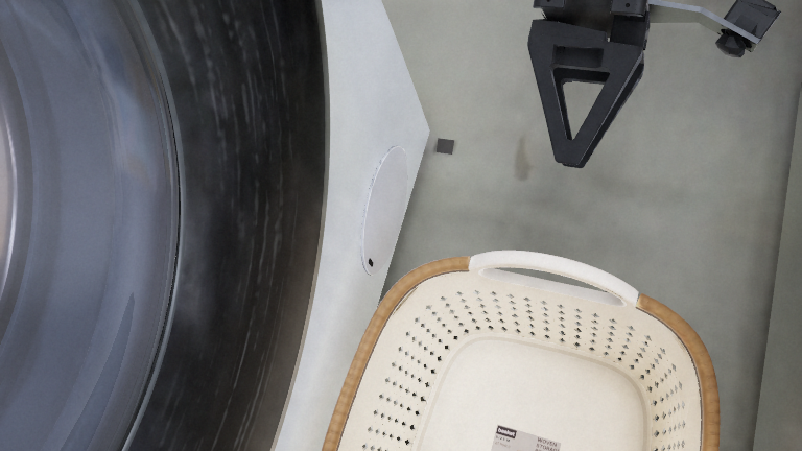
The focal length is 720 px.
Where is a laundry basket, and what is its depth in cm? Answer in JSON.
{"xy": [458, 412], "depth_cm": 61.0}
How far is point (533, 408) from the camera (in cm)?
59.4
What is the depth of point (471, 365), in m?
0.622
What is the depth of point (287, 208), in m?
0.371
